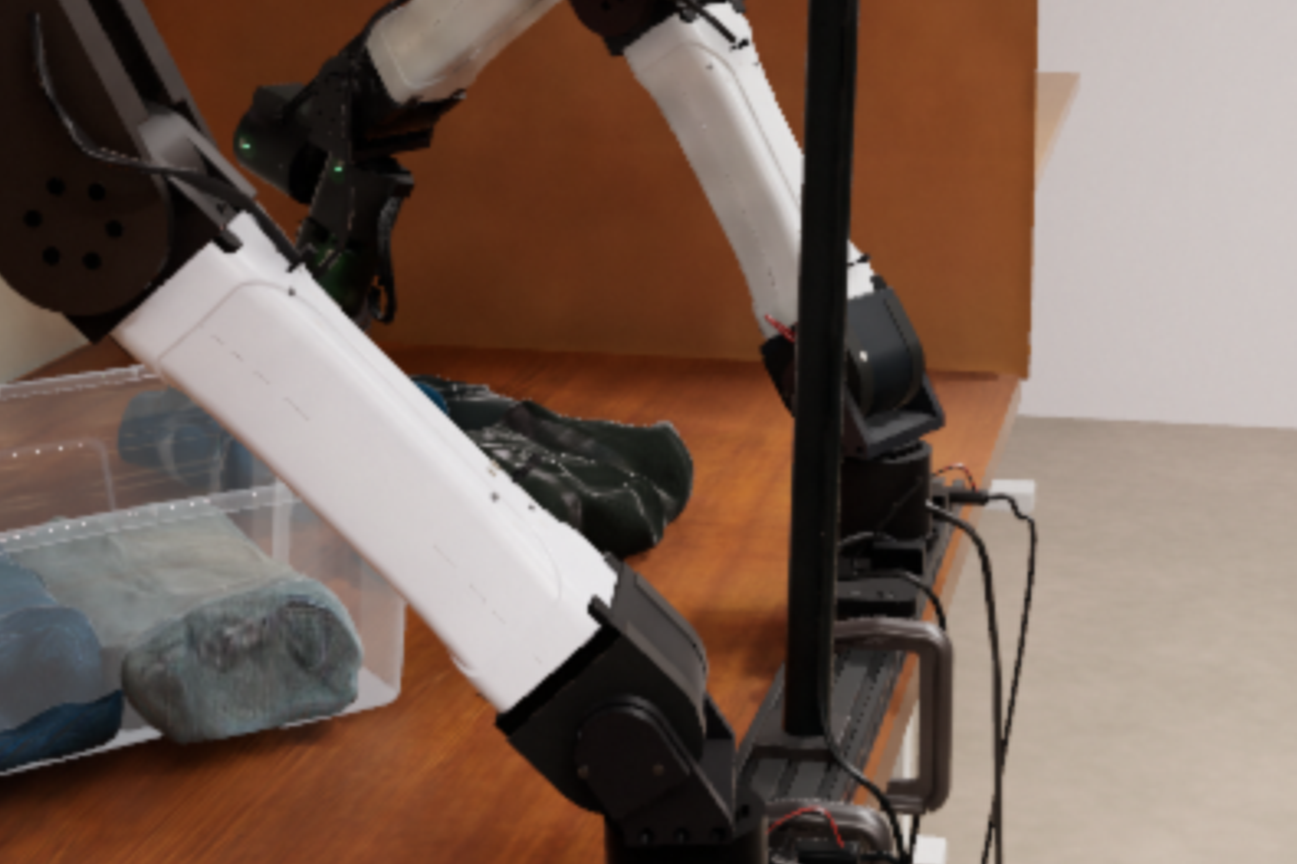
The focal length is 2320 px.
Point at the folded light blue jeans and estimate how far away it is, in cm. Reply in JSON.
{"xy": [310, 645], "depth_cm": 118.7}
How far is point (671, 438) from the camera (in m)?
1.55
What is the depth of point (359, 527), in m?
0.83
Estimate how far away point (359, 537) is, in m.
0.83
